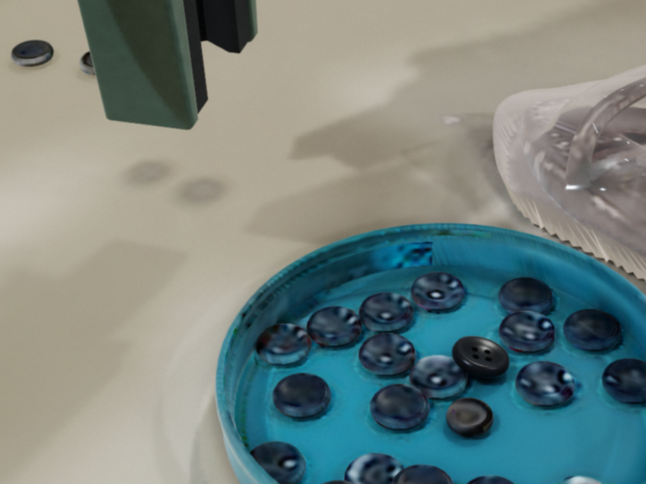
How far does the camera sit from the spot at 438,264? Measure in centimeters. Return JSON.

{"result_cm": 33.6}

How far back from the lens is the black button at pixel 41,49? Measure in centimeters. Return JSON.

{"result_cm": 43.2}

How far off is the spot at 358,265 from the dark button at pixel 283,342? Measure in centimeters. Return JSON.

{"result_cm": 3.0}

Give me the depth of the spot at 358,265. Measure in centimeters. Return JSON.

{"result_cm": 33.0}

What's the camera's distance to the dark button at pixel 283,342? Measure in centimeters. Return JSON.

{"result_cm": 31.4}

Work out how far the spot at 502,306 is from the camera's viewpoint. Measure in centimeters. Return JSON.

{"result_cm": 32.3}

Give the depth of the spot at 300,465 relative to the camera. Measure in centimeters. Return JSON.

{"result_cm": 28.2}

